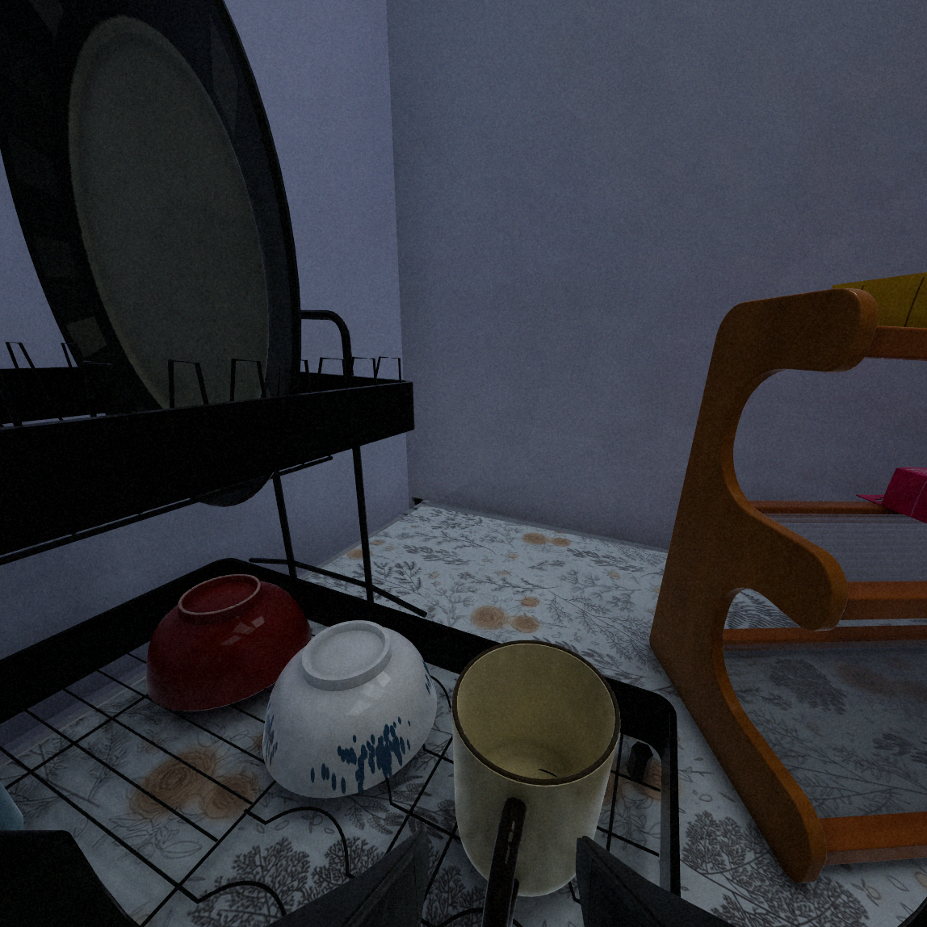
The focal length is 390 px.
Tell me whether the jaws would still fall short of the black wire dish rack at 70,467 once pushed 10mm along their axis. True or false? True
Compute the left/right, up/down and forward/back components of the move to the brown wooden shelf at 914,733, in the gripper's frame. Right by 310mm; down by 126mm; forward by 167mm
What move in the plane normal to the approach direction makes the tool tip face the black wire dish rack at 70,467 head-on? Left by 117mm; up by 94mm
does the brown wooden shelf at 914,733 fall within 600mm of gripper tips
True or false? True
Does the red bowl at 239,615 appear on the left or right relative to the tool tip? Left
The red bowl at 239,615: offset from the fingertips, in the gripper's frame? Left by 200mm; down by 43mm; forward by 190mm
